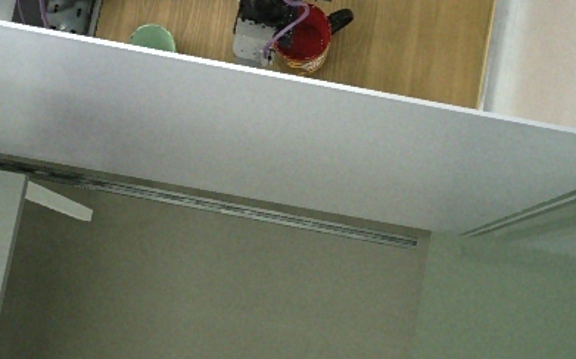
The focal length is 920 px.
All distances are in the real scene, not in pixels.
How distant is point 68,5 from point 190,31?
0.216 m

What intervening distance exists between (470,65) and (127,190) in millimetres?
947

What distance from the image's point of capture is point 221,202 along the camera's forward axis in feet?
7.317

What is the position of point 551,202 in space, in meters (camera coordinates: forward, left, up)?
(1.089, -0.317, -0.027)

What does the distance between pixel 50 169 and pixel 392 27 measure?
0.975 m

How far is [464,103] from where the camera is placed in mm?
1670

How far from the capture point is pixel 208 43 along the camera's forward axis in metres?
1.682

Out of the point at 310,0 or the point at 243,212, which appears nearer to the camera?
the point at 310,0

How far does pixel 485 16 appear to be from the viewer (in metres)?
1.692

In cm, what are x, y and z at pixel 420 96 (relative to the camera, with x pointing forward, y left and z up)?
(167.2, -24.2, 15.2)

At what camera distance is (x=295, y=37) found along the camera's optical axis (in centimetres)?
167.5

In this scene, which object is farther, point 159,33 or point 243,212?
point 243,212

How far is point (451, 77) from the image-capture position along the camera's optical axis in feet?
5.500

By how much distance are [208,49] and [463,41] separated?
1.532 ft

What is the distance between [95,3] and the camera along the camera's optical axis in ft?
5.546

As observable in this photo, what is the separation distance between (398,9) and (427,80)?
0.142m

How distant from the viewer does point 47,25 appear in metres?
1.576

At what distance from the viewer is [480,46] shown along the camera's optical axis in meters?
1.684

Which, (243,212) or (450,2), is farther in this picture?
(243,212)

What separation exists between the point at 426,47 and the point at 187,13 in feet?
1.440

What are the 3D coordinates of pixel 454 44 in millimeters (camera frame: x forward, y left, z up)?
(1684, -307, 249)
